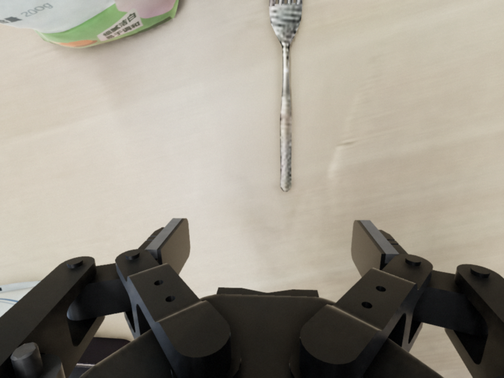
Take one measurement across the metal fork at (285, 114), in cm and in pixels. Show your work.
Actual size ≈ 14.0 cm
Opposite edges: (285, 3), (285, 191)
Size in the image = 191 − 3 = 188 px
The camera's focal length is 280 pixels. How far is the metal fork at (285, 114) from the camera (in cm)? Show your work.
Distance = focal length × actual size ÷ size in the image = 280 × 14.0 ÷ 188 = 20.9 cm
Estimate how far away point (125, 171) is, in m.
0.248
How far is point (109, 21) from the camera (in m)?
0.186
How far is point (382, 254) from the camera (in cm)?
10.6
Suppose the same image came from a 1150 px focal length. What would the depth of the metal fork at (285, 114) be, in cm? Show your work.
Distance = focal length × actual size ÷ size in the image = 1150 × 14.0 ÷ 188 = 85.6 cm
